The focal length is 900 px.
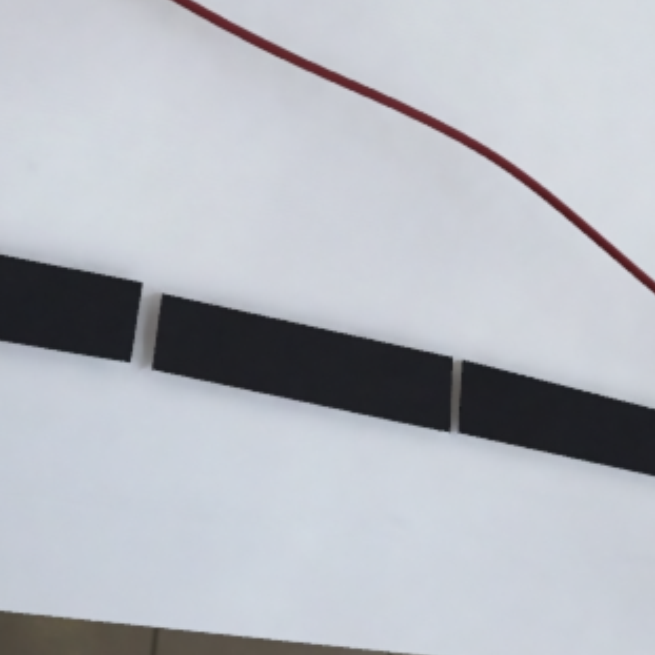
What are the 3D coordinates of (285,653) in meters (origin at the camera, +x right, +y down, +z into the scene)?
(-0.055, 0.386, 1.117)

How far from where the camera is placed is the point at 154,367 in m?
0.205

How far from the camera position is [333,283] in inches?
8.96

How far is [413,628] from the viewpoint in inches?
8.87

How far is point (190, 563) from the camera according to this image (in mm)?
205

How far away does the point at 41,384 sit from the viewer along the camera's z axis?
195 millimetres

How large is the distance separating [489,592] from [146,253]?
118 millimetres

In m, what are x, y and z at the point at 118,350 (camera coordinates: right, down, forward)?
(-0.047, 0.005, 0.202)

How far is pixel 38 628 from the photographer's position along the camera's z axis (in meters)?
1.001

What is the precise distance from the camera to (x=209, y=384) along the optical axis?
0.694 ft

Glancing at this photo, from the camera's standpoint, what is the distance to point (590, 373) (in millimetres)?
255

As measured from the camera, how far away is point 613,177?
26.6cm

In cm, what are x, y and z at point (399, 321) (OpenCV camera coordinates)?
(1.7, -0.2, 23.4)

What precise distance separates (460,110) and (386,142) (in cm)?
2.5
